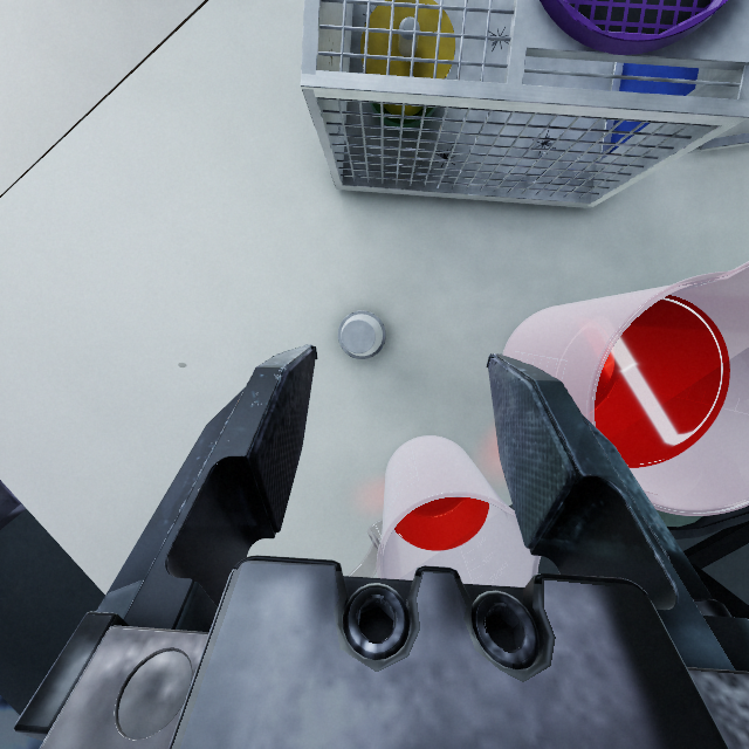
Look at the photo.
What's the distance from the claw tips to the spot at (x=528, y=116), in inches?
8.1 inches

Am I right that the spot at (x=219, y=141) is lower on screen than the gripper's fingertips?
No

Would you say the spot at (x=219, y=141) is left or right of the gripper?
Left

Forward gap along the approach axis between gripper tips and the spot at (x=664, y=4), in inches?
3.8 inches

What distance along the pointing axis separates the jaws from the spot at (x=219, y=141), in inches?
7.2 inches

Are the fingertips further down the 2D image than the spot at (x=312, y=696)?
No

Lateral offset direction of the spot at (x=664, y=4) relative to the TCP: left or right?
Right

